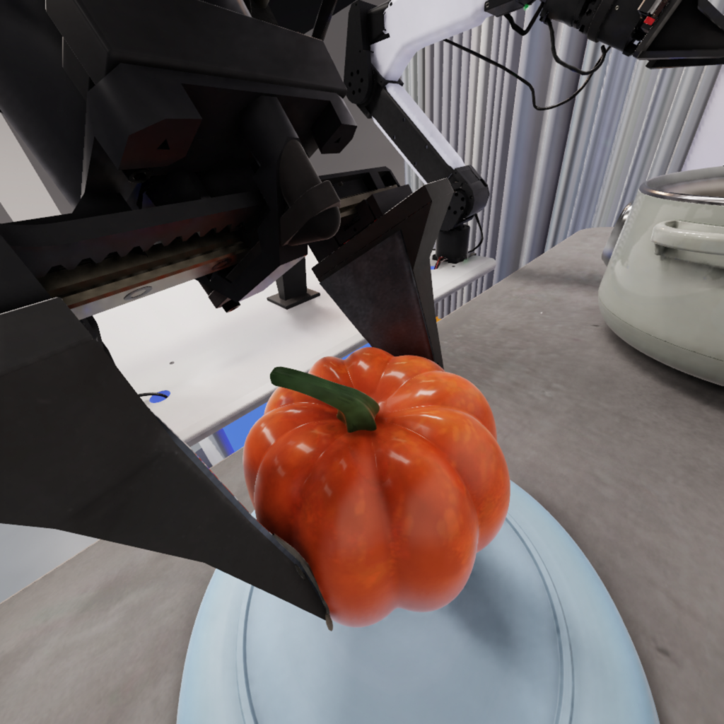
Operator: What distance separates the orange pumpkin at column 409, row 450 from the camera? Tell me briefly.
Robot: It's roughly 7.1 cm from the lens.
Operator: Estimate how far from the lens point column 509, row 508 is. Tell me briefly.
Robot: Point column 509, row 508 sits about 15.5 cm away.
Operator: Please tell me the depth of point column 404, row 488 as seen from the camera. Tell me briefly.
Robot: Somewhere near 6.5 cm.
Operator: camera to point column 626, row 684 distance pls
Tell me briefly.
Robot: Roughly 10.4 cm from the viewpoint.
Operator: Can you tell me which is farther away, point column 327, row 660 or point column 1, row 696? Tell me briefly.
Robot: Point column 1, row 696, it's more distant.
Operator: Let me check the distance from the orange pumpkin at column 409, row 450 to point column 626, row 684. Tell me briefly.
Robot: They're about 12.4 cm apart.
